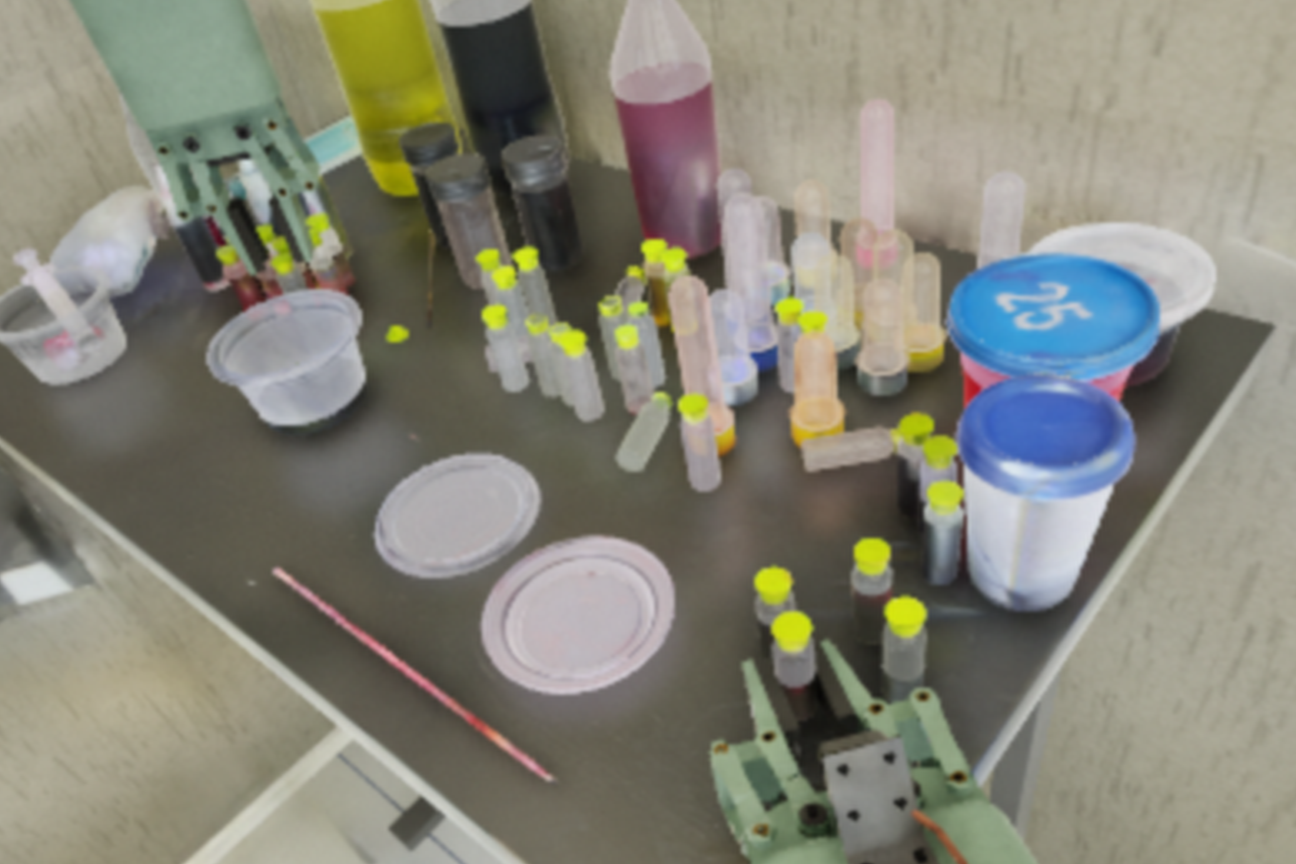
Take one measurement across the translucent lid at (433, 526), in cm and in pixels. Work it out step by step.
Real size ~ 9.9 cm
Edge pixels: (379, 554), (531, 477)
Size in pixels = sqrt((531 - 379)**2 + (554 - 477)**2) = 170 px
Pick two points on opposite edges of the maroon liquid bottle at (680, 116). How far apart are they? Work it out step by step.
Real size ~ 6.5 cm
Edge pixels: (621, 126), (714, 112)
Size in pixels = sqrt((714 - 621)**2 + (126 - 112)**2) = 94 px
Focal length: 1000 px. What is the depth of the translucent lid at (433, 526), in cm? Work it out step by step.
Distance = focal length * real size / size in pixels = 1000 * 9.9 / 170 = 58.2 cm
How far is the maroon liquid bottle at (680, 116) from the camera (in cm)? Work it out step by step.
Distance = focal length * real size / size in pixels = 1000 * 6.5 / 94 = 69.1 cm
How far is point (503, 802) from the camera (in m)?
0.459
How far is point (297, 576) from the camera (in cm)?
58.7
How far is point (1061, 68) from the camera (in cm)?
60.1
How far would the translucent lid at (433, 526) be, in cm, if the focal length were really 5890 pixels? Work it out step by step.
Distance = focal length * real size / size in pixels = 5890 * 9.9 / 170 = 343.0 cm
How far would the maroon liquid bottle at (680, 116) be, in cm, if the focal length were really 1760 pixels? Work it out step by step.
Distance = focal length * real size / size in pixels = 1760 * 6.5 / 94 = 121.7 cm
